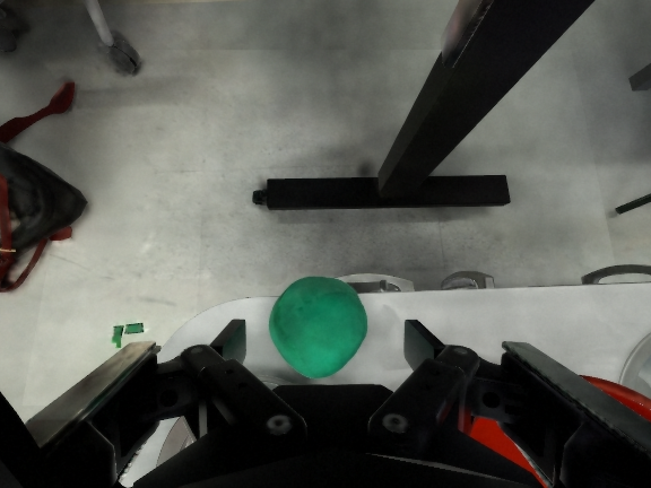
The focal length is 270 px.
Figure out whether the surface at column 354, row 412 or the surface at column 488, row 51 is nearer the camera.

the surface at column 354, row 412

How far is the surface at column 489, row 333 located from the surface at column 354, row 412?

~0.194 metres

As seen in the photo, which lies farther from the camera: the surface at column 237, row 367 or the surface at column 592, row 461?

the surface at column 237, row 367

